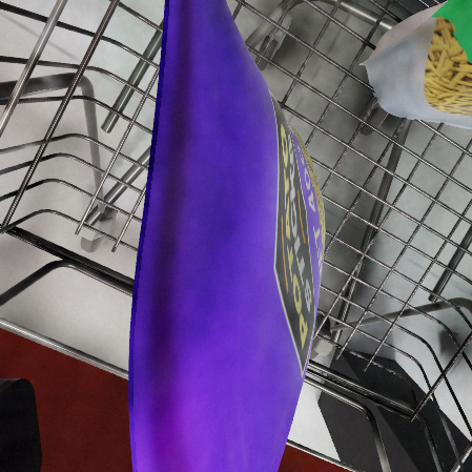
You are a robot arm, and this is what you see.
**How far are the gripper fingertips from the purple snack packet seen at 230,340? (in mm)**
Roughly 18 millimetres.

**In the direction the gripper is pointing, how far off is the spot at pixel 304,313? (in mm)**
Roughly 66 millimetres.

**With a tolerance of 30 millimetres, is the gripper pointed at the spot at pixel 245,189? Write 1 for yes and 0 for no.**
0

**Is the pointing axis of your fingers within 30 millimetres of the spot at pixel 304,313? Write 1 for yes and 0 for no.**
1

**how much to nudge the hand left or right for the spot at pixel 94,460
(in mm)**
Left 80 millimetres.

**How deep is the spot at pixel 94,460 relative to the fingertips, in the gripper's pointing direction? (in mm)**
Roughly 90 millimetres.

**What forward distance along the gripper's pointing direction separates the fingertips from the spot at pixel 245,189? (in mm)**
Roughly 15 millimetres.

